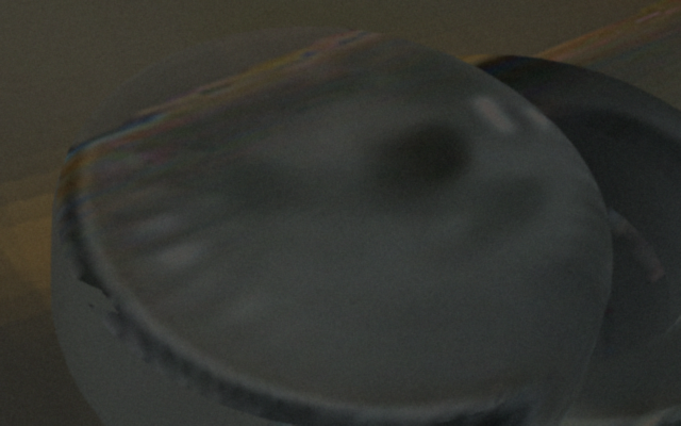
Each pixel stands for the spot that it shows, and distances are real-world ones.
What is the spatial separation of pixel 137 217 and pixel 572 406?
0.167 meters

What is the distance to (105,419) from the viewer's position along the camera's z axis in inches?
27.30

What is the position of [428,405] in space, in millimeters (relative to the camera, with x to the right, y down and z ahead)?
(27, 59, 653)

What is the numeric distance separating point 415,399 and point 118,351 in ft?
0.311

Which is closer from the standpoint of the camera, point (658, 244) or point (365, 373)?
point (365, 373)

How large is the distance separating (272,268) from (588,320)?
10.5cm

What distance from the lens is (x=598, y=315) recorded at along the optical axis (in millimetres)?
695

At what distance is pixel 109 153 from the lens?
0.712 m

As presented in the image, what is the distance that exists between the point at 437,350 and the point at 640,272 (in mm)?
193

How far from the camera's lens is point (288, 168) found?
0.717 m

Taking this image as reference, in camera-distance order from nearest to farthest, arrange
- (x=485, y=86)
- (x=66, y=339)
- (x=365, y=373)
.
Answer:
(x=365, y=373)
(x=66, y=339)
(x=485, y=86)

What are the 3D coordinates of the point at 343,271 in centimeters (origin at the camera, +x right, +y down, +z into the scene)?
(0.1, 1.9, 68.6)

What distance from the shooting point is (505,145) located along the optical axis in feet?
2.417

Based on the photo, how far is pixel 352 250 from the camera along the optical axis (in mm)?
693

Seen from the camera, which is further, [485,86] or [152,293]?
[485,86]

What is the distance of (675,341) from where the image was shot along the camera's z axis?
763 millimetres

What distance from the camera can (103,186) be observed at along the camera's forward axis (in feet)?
2.299

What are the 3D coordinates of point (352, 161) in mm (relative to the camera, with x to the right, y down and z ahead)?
(4, -18, 723)

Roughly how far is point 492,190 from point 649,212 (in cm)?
14.0

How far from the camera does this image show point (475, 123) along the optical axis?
743 mm

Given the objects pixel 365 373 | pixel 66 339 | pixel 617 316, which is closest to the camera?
pixel 365 373

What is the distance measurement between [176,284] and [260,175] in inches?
2.30

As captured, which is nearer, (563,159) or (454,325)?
(454,325)
